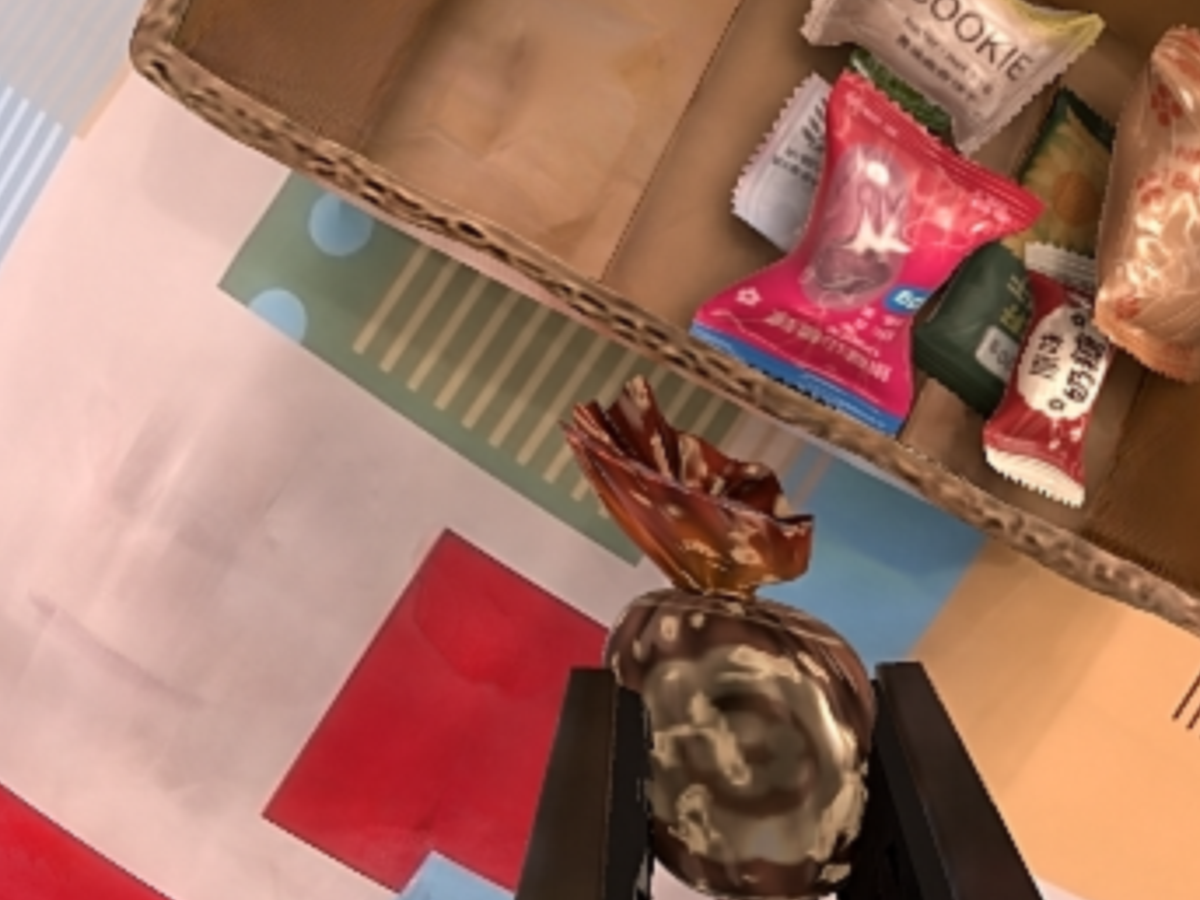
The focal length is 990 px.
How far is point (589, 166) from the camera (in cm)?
24.1
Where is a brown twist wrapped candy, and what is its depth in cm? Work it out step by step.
Pixel: (785, 705)
Edges: (651, 716), (859, 659)
Apparent size = √((859 - 651)² + (716 - 659)²) = 216 px
True size ≈ 1.7 cm
Depth = focal length · true size / apparent size = 990 · 1.7 / 216 = 7.8 cm
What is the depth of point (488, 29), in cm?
23.8
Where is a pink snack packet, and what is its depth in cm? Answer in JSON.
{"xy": [865, 292], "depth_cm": 22.0}
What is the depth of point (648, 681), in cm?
7.7
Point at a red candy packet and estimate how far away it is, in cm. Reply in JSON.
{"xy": [1037, 404], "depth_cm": 22.7}
